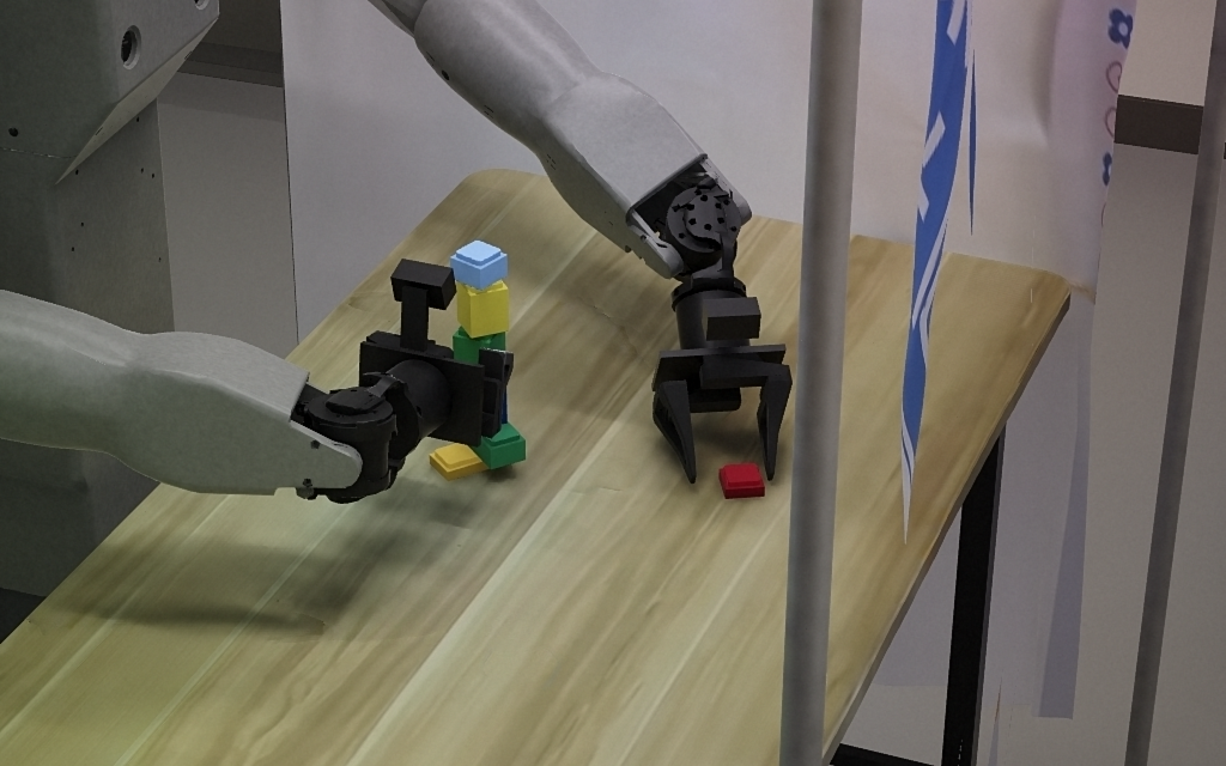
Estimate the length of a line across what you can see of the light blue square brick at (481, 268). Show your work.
Actual size ≈ 3.7 cm
Edges: (468, 244), (490, 284)
Apparent size = √((490 - 468)² + (284 - 244)²) = 46 px
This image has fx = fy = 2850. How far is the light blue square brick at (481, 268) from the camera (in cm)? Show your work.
Distance from the camera = focal length · actual size / apparent size = 2850 · 3.7 / 46 = 229.2 cm
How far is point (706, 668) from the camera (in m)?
2.064
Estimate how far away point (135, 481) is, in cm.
235.9
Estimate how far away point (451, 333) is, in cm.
249.1
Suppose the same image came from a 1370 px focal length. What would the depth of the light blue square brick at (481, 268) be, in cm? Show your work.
Distance from the camera = focal length · actual size / apparent size = 1370 · 3.7 / 46 = 110.2 cm
